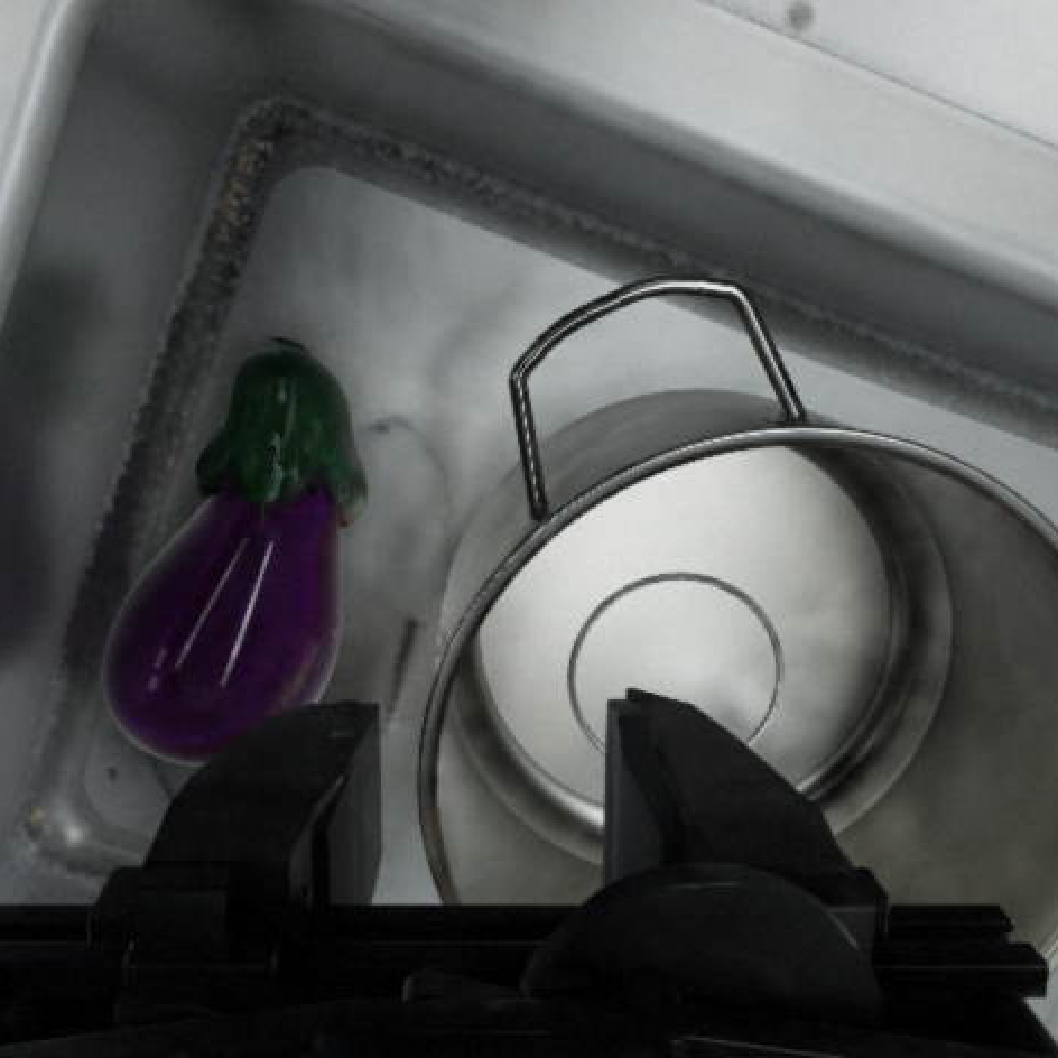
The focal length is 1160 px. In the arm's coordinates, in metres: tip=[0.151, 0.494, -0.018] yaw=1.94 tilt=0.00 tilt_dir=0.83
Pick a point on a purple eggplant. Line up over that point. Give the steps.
Purple eggplant: at (272, 543)
Going straight down, the gripper lands at: (480, 627)
Offset right in the picture ≈ -0.035 m
Offset up in the picture ≈ 0.020 m
Picture right, in the arm's axes = (cos(yaw), sin(yaw)) = (cos(1.94), sin(1.94)) = (-0.361, 0.933)
Picture up, in the arm's axes = (-sin(yaw), cos(yaw)) = (-0.933, -0.361)
Move = offset right * picture right + offset up * picture up = -0.035 * (-0.361, 0.933) + 0.020 * (-0.933, -0.361) = (-0.006, -0.040) m
Goal = tip + move = (0.151, 0.494) + (-0.006, -0.040) = (0.145, 0.454) m
Distance to move = sqrt((-0.006)^2 + (-0.040)^2) = 0.040 m
Lined up before the move (within 0.02 m)? 0.040 >= 0.02, so no
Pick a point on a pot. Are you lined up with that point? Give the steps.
Pot: at (994, 736)
Going straight down, the gripper lands at: (480, 627)
Offset right in the picture ≈ 0.081 m
Offset up in the picture ≈ -0.009 m
Picture right, in the arm's axes = (cos(yaw), sin(yaw)) = (cos(1.94), sin(1.94)) = (-0.361, 0.933)
Picture up, in the arm's axes = (-sin(yaw), cos(yaw)) = (-0.933, -0.361)
Move = offset right * picture right + offset up * picture up = 0.081 * (-0.361, 0.933) + (-0.009) * (-0.933, -0.361) = (-0.021, 0.079) m
Goal = tip + move = (0.151, 0.494) + (-0.021, 0.079) = (0.130, 0.573) m
Distance to move = sqrt((-0.021)^2 + 0.079^2) = 0.082 m
Lined up (within 0.02 m)? 0.082 >= 0.02, so no
